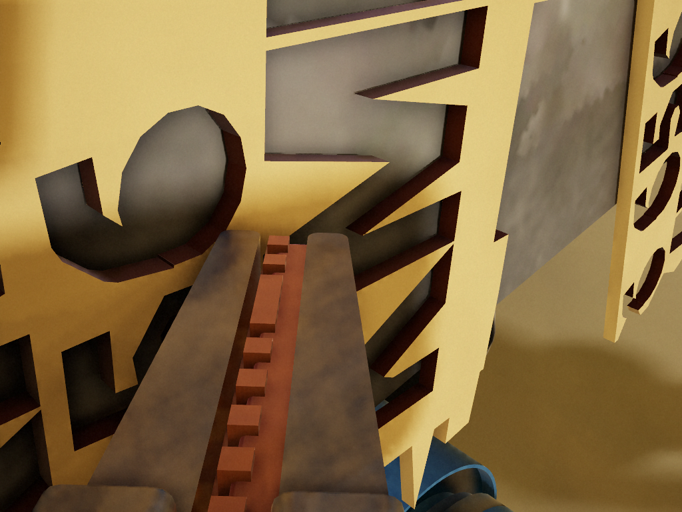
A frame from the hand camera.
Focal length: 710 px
Prompt: What's the depth to point (177, 469)? (Unit: centimeters) Format: JSON
Response: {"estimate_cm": 4.2}

Prompt: What's the depth to point (274, 225)? (Unit: centimeters) Format: JSON
Response: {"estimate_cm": 7.7}

Prompt: What's the depth to point (75, 299)? (Unit: centimeters) Format: JSON
Response: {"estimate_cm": 6.3}

Prompt: What's the depth to point (675, 182)? (Unit: centimeters) Format: JSON
Response: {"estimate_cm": 16.2}

Prompt: What's the depth to point (224, 245)? (Unit: centimeters) Format: JSON
Response: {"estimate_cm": 6.9}

Prompt: What's the depth to point (663, 115)? (Unit: centimeters) Format: JSON
Response: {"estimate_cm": 14.2}

Prompt: Give me the direct distance from point (274, 225) to point (675, 182). (Unit: centimeters) Format: JSON
Response: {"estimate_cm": 12.0}

